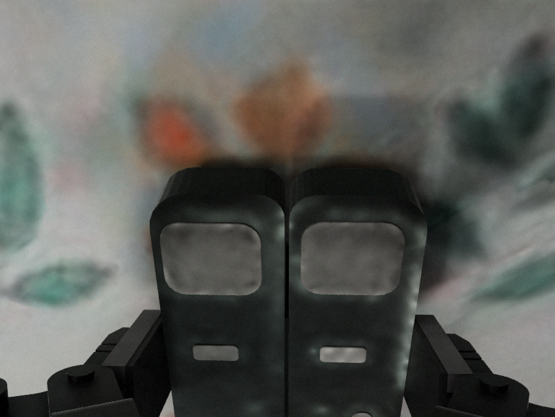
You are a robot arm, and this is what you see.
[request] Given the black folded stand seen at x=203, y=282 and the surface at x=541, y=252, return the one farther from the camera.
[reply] The surface at x=541, y=252 is the farther one.
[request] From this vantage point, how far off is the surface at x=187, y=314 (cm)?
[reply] The camera is 13.8 cm from the surface at x=187, y=314.
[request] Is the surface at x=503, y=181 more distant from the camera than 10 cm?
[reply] yep
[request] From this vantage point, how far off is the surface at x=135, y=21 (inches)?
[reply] Maybe 4.9 in.
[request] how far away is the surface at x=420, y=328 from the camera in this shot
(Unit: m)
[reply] The depth is 0.136 m.
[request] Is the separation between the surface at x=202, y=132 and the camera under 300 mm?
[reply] yep
